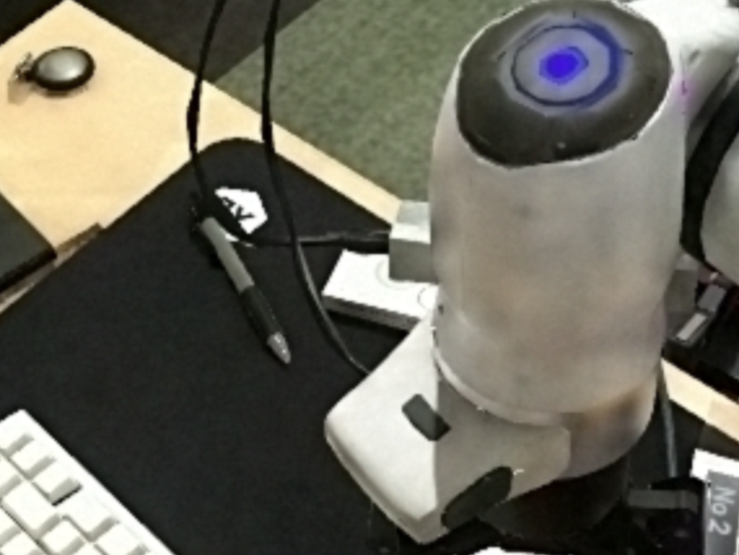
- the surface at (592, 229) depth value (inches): 21.3
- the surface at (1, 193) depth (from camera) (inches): 41.1
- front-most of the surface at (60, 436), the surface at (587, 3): surface at (587, 3)
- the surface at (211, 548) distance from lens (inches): 34.2
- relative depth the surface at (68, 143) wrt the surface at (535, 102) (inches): 21.0
